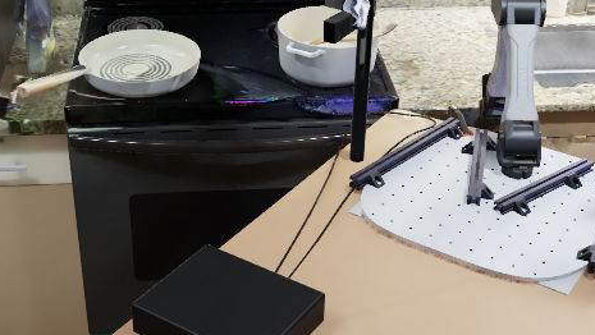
Prompt: What's the range from the camera to the frying pan at pixel (113,44)?
Response: approximately 2.43m

Prompt: From where this photo was taken, how far away is the surface at (282,72)?
Response: approximately 2.40m

Prompt: what depth is the surface at (105,248) at
Response: approximately 2.41m

Prompt: The surface at (13,322) vs the surface at (504,233): is the first one nearer the camera? Answer yes or no.
Response: no

